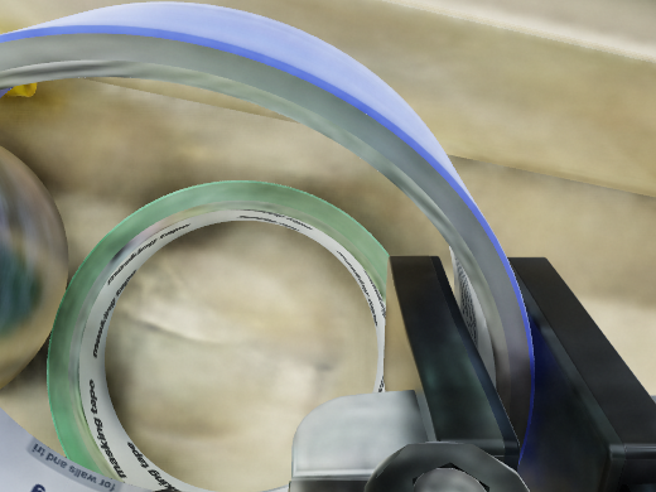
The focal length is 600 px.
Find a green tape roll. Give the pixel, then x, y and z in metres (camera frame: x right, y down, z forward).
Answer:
(71, 381), at (-0.060, 0.032, 0.141)

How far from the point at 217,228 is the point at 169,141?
29 millimetres

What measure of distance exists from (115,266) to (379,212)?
0.08m

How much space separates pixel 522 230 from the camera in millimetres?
183

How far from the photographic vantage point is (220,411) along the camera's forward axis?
169 mm

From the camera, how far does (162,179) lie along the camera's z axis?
0.564ft

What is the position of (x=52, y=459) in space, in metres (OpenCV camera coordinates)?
(-0.045, 0.035, 0.099)

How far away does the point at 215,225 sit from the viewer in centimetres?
17.3

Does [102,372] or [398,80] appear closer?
[398,80]

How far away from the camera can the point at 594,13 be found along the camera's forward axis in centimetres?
10.2

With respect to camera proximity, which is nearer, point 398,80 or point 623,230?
point 398,80

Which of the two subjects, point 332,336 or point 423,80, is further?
point 332,336

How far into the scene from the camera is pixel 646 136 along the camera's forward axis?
5.46 inches

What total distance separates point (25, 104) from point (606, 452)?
0.17 m

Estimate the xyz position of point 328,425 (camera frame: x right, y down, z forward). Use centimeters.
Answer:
(0.0, 1.6, 5.5)

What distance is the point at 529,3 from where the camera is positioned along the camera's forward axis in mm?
101

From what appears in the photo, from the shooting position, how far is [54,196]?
6.63 inches

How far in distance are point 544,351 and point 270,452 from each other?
123 millimetres
